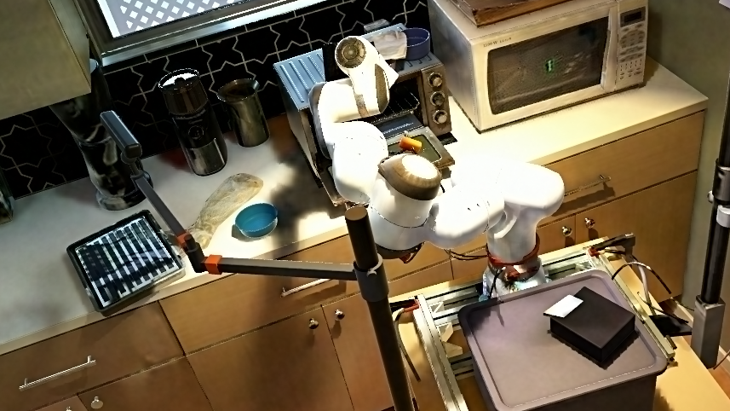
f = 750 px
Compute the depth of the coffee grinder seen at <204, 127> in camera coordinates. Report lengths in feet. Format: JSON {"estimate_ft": 7}
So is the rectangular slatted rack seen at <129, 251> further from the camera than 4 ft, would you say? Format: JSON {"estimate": true}
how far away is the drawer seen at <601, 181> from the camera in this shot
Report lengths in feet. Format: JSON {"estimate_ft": 7}
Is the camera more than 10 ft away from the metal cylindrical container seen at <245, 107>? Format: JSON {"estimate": false}
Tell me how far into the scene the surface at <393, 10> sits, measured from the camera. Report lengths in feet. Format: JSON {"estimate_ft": 8}
